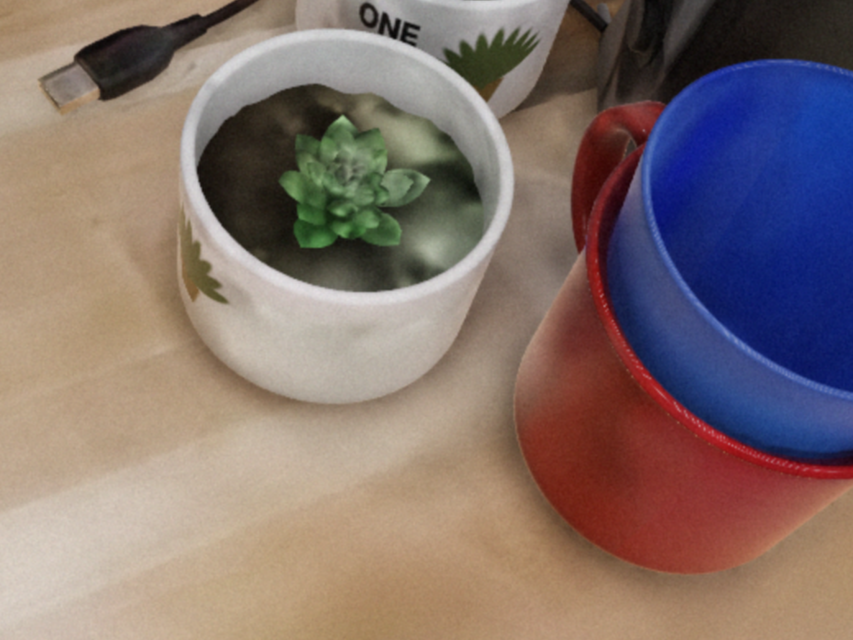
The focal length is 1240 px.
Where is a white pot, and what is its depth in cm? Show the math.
Position in the image: (394, 187)
Edge pixels: (340, 403), (349, 29)
Apparent size = √((349 - 340)² + (403 - 29)²) = 374 px
Physical size ≈ 9.4 cm
Distance = focal length · physical size / apparent size = 1240 · 9.4 / 374 = 31.2 cm
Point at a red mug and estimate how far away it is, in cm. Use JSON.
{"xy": [578, 383], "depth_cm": 27.7}
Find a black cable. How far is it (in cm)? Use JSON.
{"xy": [109, 68], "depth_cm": 35.2}
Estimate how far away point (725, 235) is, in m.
0.310
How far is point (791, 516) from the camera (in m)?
0.275
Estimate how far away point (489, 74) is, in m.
0.350
